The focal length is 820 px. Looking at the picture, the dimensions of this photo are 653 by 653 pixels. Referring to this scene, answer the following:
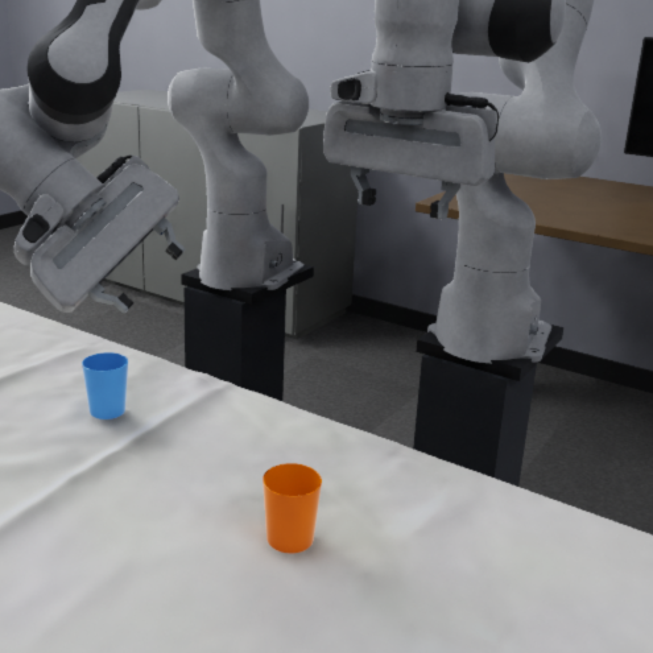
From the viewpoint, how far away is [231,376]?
154.6 centimetres

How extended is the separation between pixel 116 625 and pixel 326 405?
6.539ft

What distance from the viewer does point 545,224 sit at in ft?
7.375

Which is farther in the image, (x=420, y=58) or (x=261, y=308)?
(x=261, y=308)

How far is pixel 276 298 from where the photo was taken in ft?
5.150

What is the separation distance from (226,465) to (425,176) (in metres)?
0.449

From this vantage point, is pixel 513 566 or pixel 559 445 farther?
pixel 559 445

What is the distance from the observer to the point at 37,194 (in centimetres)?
91.3

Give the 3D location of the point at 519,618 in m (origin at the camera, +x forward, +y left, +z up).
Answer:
(0.837, -0.191, -0.289)

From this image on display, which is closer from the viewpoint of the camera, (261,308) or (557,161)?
(557,161)

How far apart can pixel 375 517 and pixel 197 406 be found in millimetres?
347

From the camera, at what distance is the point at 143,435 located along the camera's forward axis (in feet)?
3.633

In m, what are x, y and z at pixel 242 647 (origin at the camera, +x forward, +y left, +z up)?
(0.778, 0.080, -0.300)

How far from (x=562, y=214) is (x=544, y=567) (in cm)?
162.8

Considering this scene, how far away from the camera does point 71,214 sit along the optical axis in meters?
0.929

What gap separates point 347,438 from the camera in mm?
1142

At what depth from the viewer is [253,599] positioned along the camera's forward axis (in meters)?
0.838
